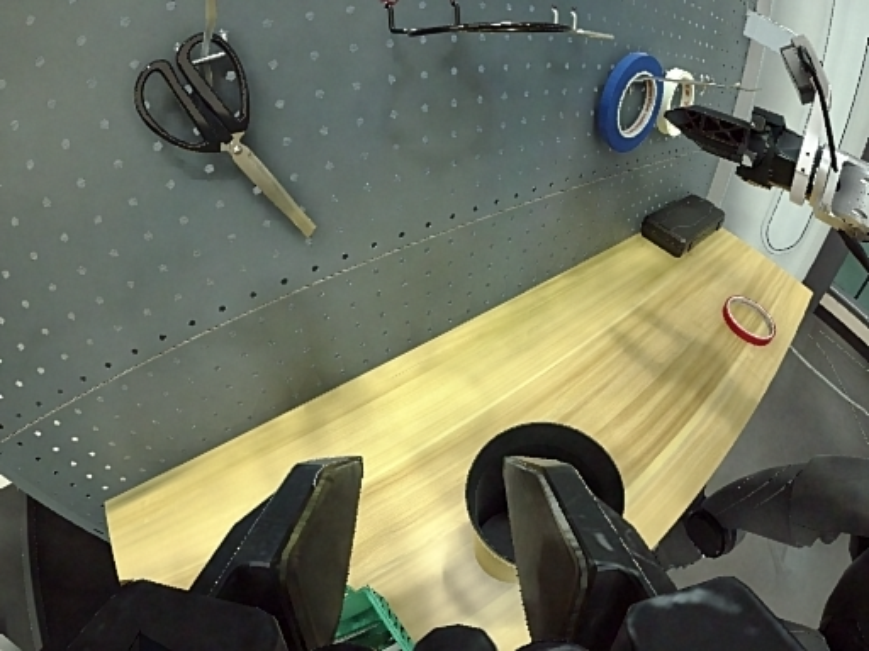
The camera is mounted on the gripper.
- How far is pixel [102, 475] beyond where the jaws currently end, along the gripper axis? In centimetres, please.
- about 15.1cm
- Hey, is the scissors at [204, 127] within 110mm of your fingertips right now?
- nope
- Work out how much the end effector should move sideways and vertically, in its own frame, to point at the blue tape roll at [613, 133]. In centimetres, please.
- 18.6cm right, then 19.0cm up
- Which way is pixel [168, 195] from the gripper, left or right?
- left
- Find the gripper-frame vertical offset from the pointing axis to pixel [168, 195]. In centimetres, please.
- 9.3cm up
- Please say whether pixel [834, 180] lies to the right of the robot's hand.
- yep
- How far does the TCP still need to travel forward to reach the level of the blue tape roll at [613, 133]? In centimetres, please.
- about 29.7cm
